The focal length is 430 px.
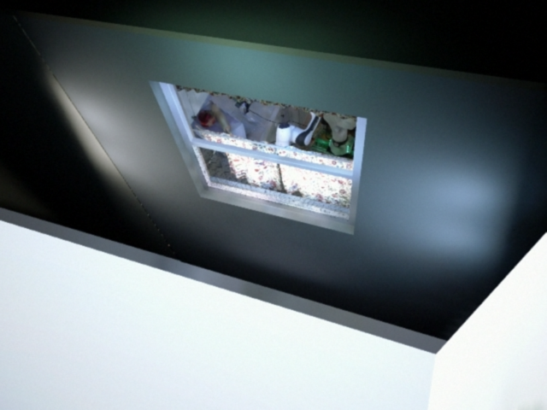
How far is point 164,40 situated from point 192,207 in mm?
1346

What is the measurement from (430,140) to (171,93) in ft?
3.781

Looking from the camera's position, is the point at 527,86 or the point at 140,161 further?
the point at 140,161

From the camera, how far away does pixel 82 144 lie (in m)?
2.582

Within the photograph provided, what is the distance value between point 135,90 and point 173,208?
1.115 meters

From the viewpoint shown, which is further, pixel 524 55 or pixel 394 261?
pixel 394 261

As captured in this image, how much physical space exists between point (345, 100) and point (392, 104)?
0.554ft

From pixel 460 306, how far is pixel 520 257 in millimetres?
760

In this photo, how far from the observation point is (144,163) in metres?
2.501

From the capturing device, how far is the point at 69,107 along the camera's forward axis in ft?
7.439

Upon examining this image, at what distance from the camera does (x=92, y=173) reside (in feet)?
9.485

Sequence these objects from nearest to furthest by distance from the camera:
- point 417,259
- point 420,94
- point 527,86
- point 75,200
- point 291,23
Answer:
point 527,86 → point 420,94 → point 291,23 → point 417,259 → point 75,200

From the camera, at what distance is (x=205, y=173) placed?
249.9 centimetres

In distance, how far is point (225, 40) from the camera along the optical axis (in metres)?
1.516

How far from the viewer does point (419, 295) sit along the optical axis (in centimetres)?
273.2

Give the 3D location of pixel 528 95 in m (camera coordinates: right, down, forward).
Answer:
(0.775, -0.333, 1.292)

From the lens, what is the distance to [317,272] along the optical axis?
2.992 meters

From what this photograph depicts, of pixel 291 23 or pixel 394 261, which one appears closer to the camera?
pixel 291 23

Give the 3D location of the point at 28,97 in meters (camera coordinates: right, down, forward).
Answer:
(-1.341, -0.587, 2.331)

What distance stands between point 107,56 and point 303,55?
893 mm

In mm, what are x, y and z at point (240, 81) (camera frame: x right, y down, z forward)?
(-129, -482, 1662)

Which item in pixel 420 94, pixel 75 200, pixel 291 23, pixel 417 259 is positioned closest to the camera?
pixel 420 94

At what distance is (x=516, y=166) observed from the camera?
1.548 meters
